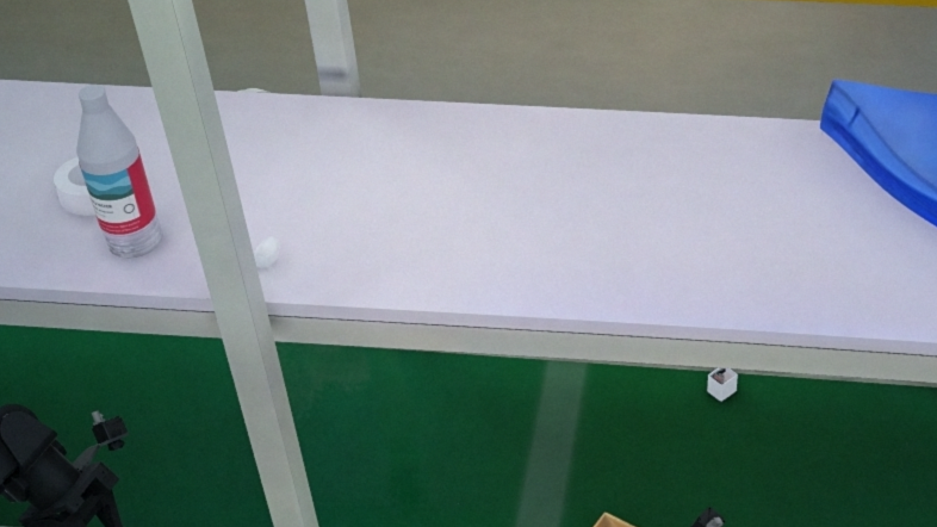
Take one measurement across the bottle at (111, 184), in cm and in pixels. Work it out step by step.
True span ~ 6.3 cm
Edges: (88, 192), (145, 174)
Apparent span = sqrt((145 - 88)**2 + (192 - 174)**2) = 60 px
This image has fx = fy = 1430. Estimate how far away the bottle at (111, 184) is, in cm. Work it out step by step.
Depth = focal length * true span / apparent span = 1430 * 6.3 / 60 = 150.2 cm
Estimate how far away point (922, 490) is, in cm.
196.3
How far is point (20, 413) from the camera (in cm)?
143.8
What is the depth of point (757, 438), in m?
2.04
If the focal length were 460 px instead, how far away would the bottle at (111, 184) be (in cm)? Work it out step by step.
Depth = focal length * true span / apparent span = 460 * 6.3 / 60 = 48.3 cm
